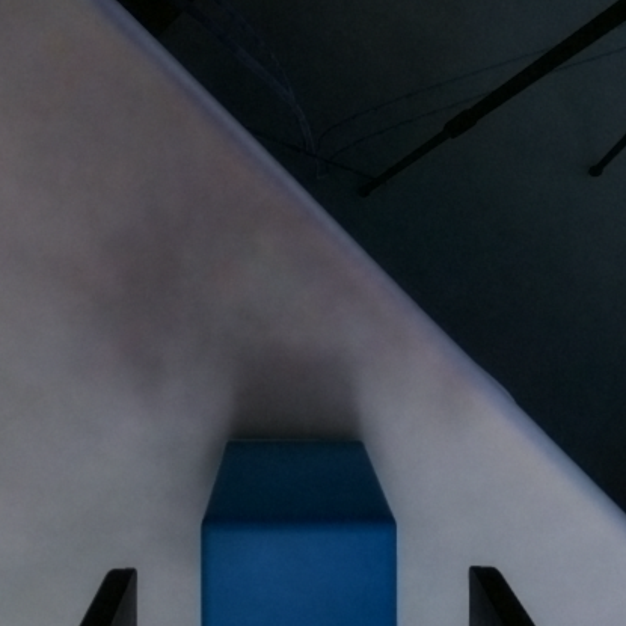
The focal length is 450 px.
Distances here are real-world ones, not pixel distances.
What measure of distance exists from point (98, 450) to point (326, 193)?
0.787m

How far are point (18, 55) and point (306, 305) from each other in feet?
0.457

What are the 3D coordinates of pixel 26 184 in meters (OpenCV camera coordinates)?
(-0.105, -0.048, 0.149)

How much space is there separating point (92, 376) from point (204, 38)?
893 millimetres

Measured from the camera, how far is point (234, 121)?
15.6 centimetres

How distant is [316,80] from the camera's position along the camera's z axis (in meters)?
0.848

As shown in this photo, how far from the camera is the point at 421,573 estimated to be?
0.599 ft

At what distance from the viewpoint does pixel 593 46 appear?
877mm

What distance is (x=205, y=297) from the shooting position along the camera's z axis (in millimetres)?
161

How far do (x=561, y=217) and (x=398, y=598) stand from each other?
36.77 inches

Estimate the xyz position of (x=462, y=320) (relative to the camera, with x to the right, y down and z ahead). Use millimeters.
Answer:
(294, -2, 948)

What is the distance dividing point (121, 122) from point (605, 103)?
3.498 feet

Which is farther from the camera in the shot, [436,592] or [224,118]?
[436,592]

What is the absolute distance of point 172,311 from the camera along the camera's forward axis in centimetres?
16.1

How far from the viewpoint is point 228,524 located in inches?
4.79

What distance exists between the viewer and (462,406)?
0.571 feet

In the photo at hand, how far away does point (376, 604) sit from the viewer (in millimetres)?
127

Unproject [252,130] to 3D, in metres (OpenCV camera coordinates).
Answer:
(-0.050, -0.147, 0.328)

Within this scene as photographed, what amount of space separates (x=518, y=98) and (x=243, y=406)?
0.967 metres

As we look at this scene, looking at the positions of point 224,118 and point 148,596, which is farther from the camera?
point 148,596
